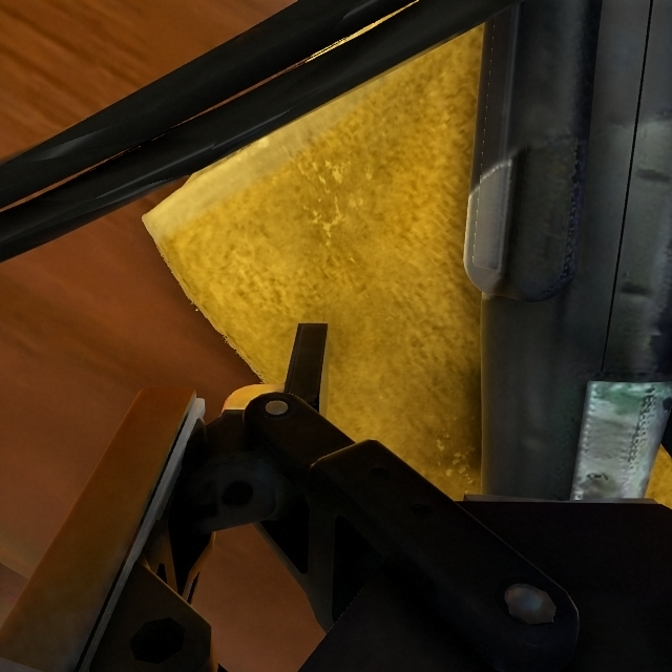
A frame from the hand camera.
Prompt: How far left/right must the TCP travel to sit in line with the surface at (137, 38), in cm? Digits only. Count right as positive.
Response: -9.7

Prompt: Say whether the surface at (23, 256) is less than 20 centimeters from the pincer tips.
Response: Yes

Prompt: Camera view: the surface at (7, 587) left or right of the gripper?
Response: left

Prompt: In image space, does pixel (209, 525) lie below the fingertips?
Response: Yes

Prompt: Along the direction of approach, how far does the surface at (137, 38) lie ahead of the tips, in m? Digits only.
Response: 0.053

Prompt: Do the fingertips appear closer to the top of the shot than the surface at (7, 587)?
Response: Yes

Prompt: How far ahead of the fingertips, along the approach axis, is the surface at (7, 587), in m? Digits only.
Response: 0.017

